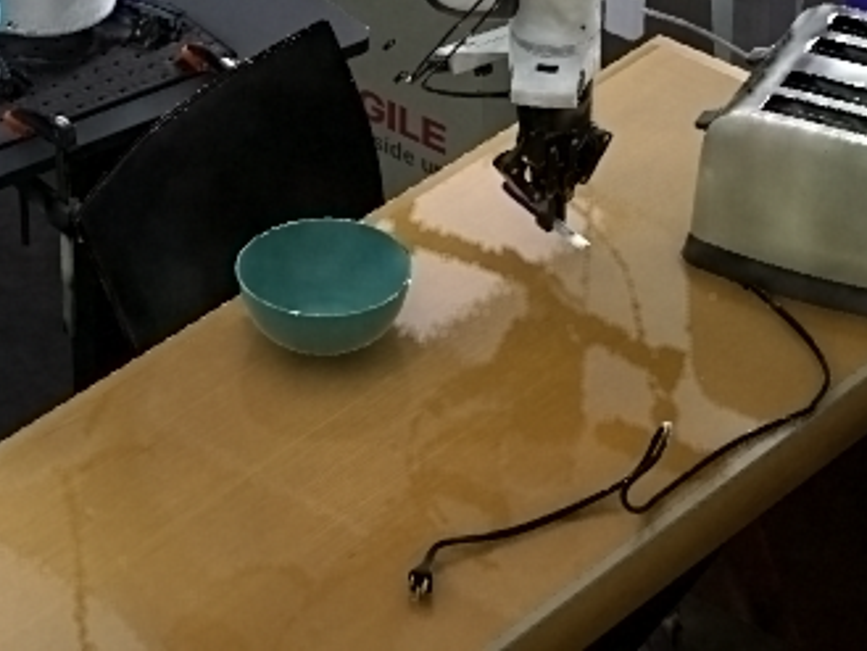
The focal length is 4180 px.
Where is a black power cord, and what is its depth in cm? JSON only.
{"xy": [420, 581], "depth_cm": 368.8}
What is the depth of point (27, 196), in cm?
429.2
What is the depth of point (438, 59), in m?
4.09
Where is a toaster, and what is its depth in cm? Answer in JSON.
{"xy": [818, 146], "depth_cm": 403.5}
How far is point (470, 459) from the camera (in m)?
3.87
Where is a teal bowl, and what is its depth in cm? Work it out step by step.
Pixel: (304, 296)
Edges: (239, 287), (407, 287)
Apparent size = 407 - 239 = 168 px
Actual size ≈ 16.0 cm
Depth = focal length · actual size / apparent size = 4180 · 16.0 / 168 = 398.1 cm
